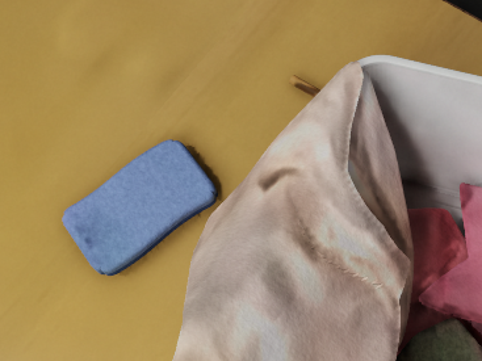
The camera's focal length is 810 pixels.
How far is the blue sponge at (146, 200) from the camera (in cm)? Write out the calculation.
True size ≈ 11.0 cm
Opposite edges: (80, 250), (198, 163)
Size in pixels = √((198 − 80)² + (250 − 163)²) = 147 px
Depth = focal length × true size / size in pixels = 810 × 11.0 / 147 = 60.6 cm
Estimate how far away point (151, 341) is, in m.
0.59
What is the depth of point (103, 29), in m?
0.69
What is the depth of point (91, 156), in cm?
65.1
